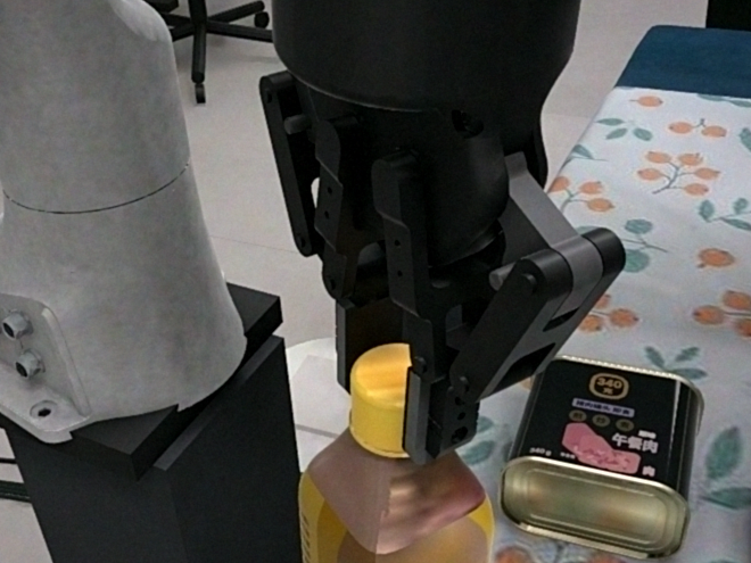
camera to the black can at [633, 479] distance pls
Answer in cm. 46.7 centimeters.
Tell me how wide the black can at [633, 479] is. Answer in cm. 8.8 centimeters.
